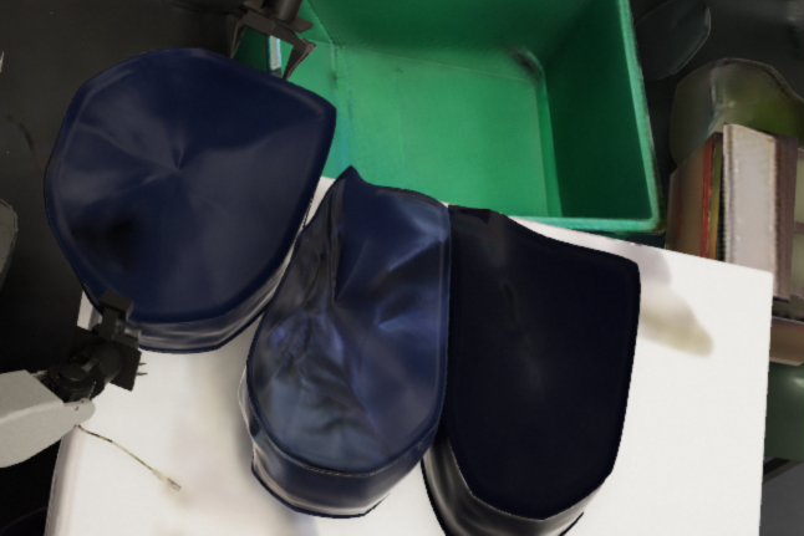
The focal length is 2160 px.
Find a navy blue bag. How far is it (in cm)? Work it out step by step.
Location: (375, 309)
Opposite edges: (307, 514), (400, 188)
Size in pixels = sqrt((400 - 307)**2 + (514 - 188)**2) = 339 px
Real size ~ 50.6 cm
Distance from the camera = focal length * real size / size in pixels = 2160 * 50.6 / 339 = 322.4 cm
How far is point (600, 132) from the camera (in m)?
4.13
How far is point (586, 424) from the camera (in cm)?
324.1
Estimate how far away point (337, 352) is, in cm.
309.9
